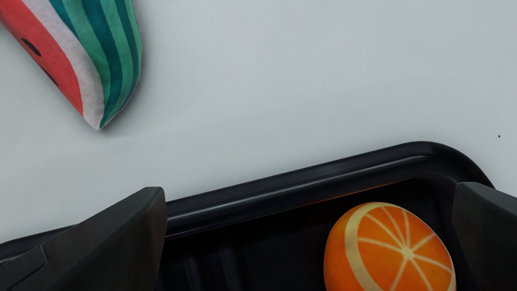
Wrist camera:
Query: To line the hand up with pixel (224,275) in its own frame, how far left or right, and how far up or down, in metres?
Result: Move 0.029 meters left and 0.085 meters down.
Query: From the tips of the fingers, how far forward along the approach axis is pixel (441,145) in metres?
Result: Pixel (441,145) is 0.092 meters ahead.
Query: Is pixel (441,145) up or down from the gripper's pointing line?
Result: You'd move down.
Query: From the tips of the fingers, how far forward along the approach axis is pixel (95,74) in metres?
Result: Pixel (95,74) is 0.084 meters ahead.
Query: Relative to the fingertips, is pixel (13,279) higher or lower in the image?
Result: Pixel (13,279) is lower in the image.
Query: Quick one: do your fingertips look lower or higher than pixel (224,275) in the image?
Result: In the image, the fingertips appear higher than pixel (224,275).
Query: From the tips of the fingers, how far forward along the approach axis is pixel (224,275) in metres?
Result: Pixel (224,275) is 0.081 meters ahead.
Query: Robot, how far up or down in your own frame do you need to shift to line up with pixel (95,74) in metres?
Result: Moving 0.011 meters up aligns it.
